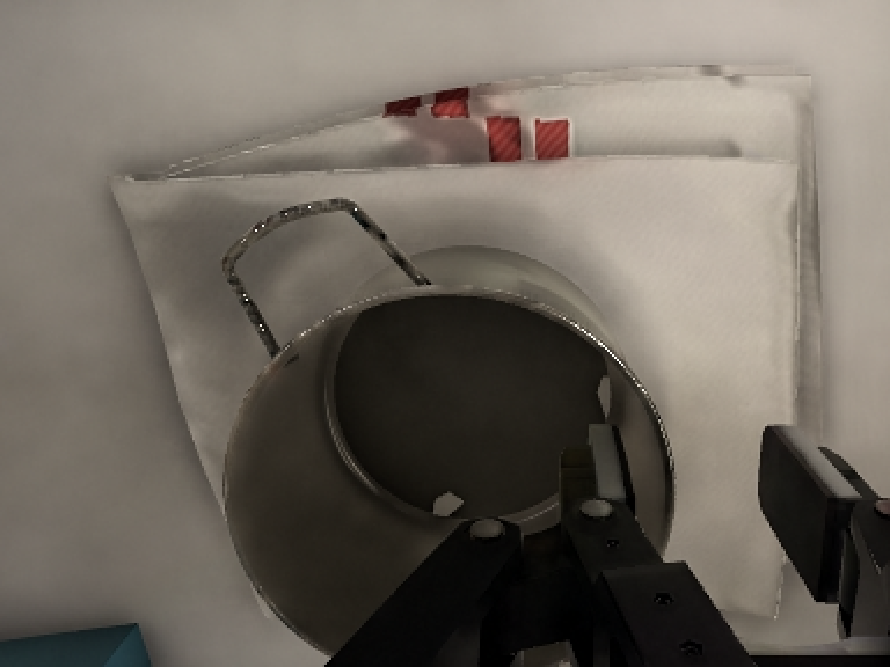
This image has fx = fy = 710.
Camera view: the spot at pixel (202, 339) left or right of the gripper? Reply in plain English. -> I'm going with left.
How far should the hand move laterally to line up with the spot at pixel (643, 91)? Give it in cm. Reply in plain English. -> 0.7 cm to the left to line up with the spot at pixel (643, 91).
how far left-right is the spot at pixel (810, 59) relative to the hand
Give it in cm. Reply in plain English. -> Should be 4.0 cm to the right.
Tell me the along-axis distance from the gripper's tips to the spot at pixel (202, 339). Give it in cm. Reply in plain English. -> Approx. 3.6 cm.
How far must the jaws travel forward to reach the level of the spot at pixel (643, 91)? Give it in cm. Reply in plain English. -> 5.1 cm or so.
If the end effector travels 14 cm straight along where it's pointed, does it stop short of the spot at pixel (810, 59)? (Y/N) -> N
